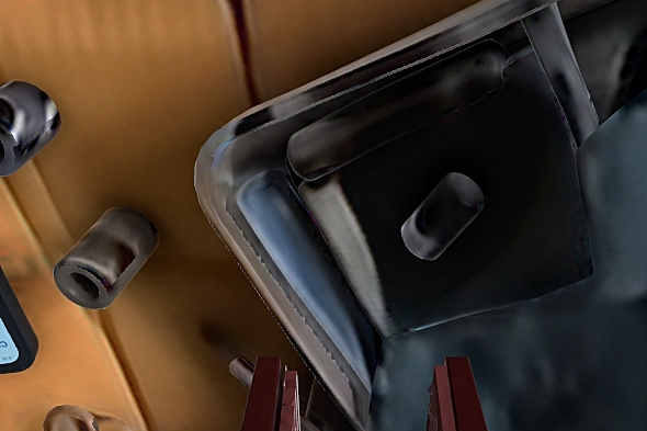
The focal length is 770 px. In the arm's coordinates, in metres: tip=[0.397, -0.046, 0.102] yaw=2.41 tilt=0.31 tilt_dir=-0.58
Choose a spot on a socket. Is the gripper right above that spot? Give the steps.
Socket: pixel (460, 212)
Where the gripper would land: (444, 196)
Error right in the image ≈ 0.004 m
Error up in the image ≈ -0.003 m
Image right, in the arm's axes = (cos(yaw), sin(yaw)) = (cos(2.41), sin(2.41)) = (-0.744, 0.668)
Image up, in the arm's axes = (-sin(yaw), cos(yaw)) = (-0.668, -0.744)
Move = error right × image right + error up × image up = 0.004 × (-0.744, 0.668) + (-0.003) × (-0.668, -0.744) = (-0.001, 0.005) m
Goal = tip + move = (0.397, -0.046) + (-0.001, 0.005) = (0.396, -0.041) m
Length of the move = √((-0.001)² + 0.005²) = 0.005 m
Lined up (within 0.02 m)? 0.005 < 0.02, so yes
